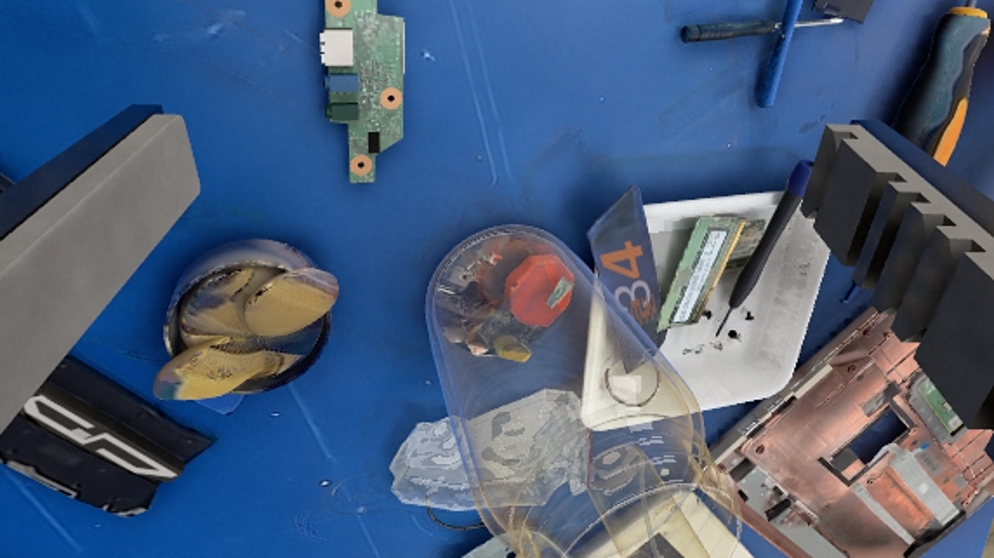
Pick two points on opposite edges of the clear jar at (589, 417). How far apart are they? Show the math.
Real size ≈ 7.4 cm
Endpoints: (464, 469), (682, 379)
Size in the image = √((682 − 464)² + (469 − 379)²) = 236 px
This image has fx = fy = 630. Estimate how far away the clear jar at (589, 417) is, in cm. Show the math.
Distance = focal length × real size / size in the image = 630 × 7.4 / 236 = 19.8 cm
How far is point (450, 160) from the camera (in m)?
0.26
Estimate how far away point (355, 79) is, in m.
0.23
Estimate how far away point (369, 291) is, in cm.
27.6
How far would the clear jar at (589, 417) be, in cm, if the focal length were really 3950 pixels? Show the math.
Distance = focal length × real size / size in the image = 3950 × 7.4 / 236 = 123.9 cm
